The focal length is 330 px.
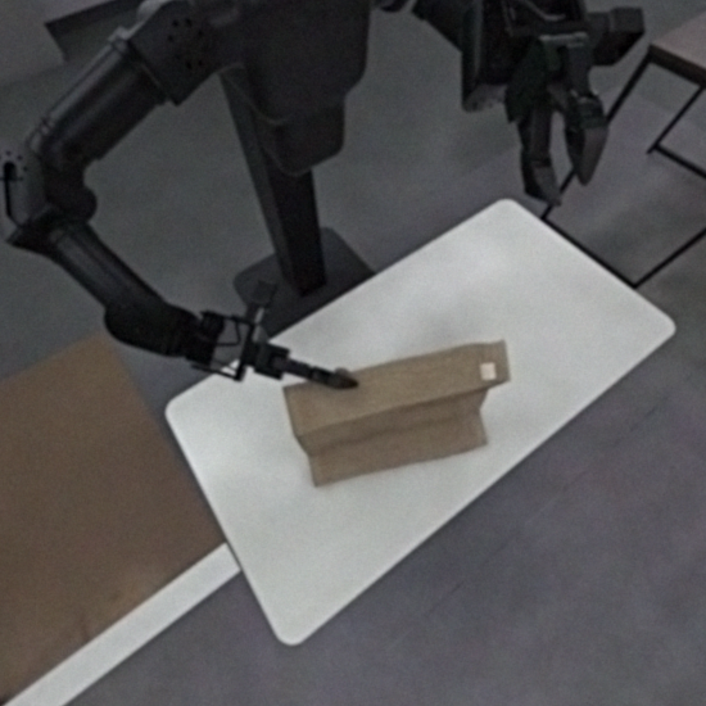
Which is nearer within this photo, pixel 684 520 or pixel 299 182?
pixel 299 182

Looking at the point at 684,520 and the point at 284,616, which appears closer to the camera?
the point at 284,616

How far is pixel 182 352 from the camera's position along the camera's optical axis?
52.3cm

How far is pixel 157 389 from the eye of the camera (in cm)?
165.6

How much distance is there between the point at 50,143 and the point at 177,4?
0.26 m

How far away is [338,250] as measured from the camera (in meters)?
1.63

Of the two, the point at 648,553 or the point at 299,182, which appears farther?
the point at 648,553

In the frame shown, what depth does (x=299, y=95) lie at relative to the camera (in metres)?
0.65

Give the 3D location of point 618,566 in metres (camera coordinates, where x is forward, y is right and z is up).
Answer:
(1.336, 1.061, -0.865)

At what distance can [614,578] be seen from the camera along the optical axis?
4.325 ft

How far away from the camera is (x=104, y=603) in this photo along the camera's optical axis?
1257mm

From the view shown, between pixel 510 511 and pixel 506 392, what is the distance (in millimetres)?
891

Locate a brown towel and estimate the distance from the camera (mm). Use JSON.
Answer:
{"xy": [392, 435], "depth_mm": 741}

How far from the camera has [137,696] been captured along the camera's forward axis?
3.733 feet

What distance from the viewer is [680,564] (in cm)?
134.2

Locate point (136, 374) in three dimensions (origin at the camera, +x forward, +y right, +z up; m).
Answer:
(1.693, -1.138, -0.119)

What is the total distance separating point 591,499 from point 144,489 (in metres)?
1.97

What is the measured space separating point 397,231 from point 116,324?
1.88 m
